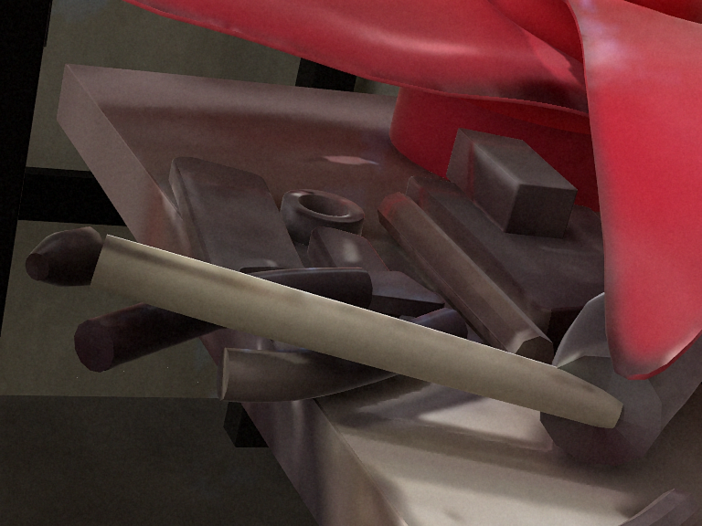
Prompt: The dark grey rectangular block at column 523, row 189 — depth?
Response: 43.4cm

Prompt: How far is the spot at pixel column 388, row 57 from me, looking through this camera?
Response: 46.5cm

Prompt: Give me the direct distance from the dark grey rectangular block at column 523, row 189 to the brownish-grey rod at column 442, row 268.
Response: 3.4cm

